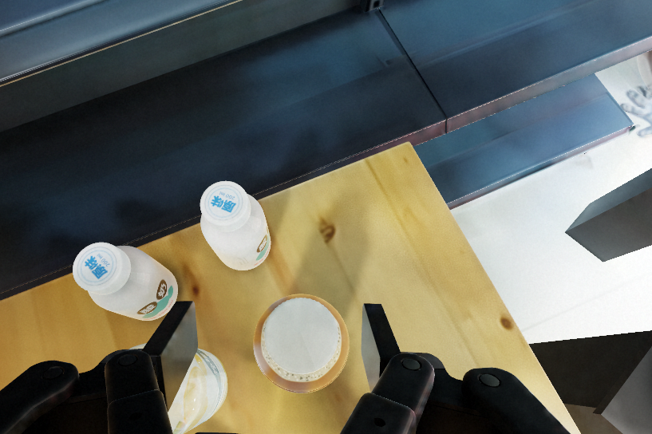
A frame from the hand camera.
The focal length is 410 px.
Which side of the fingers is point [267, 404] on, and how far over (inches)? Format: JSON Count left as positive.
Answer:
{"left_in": 1.0}
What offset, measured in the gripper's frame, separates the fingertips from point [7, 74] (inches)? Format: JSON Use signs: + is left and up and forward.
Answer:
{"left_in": 8.2, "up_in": 4.1, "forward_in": 6.4}
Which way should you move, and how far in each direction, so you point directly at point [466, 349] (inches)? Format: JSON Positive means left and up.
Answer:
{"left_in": -6.8, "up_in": -5.8}
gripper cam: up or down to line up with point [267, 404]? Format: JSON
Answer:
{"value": "down"}
